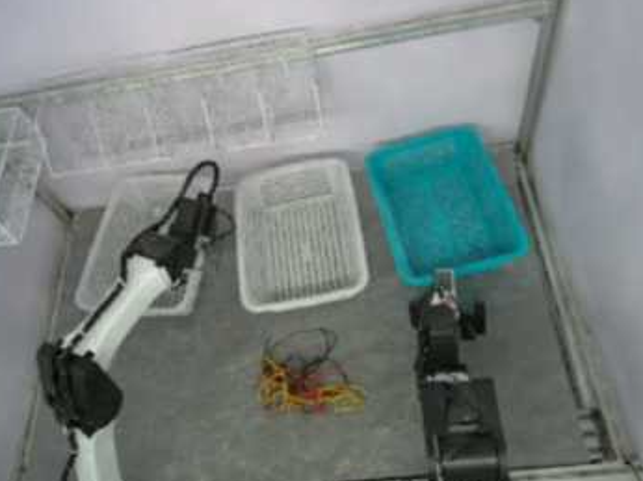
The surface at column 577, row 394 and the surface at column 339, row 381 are 459 millimetres apart.
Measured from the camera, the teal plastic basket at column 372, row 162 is 1248 millimetres away.
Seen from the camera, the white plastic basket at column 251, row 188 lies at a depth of 1289 millimetres.
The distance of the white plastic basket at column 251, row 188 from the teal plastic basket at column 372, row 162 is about 288 millimetres.
